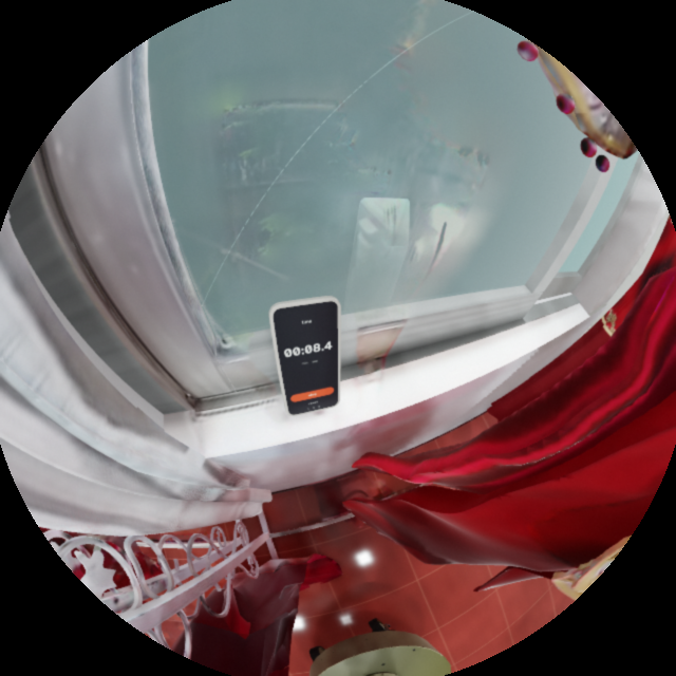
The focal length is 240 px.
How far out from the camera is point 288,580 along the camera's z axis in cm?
50.6

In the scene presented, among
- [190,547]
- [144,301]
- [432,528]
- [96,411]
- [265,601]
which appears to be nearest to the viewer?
[96,411]

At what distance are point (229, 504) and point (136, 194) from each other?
1.900ft

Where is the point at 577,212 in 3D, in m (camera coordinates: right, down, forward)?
(0.448, -0.234, 0.253)

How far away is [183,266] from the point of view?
180 millimetres

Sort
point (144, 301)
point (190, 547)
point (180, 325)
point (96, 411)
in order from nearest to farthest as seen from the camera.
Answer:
point (96, 411) → point (144, 301) → point (180, 325) → point (190, 547)

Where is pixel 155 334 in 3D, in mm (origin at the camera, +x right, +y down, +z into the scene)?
(-181, -4, 196)

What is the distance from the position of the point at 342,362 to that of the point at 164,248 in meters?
0.286

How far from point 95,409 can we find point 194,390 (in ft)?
0.629

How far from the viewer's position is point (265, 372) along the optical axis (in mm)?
320

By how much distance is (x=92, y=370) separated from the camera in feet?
0.370

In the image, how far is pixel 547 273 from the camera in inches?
14.47

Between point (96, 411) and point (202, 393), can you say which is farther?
point (202, 393)

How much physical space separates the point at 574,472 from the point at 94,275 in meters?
0.331

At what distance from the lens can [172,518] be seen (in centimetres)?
21.9

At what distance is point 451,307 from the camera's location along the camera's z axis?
0.351 metres

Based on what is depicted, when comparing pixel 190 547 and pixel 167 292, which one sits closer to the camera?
pixel 167 292

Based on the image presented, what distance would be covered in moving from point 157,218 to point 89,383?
0.421ft

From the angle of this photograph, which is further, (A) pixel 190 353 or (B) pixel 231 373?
(B) pixel 231 373

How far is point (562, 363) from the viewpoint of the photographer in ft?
1.297

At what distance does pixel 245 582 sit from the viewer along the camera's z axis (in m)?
0.505

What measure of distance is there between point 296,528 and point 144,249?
120.5 cm

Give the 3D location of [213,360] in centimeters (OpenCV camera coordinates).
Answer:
(-14.6, 2.7, 26.2)
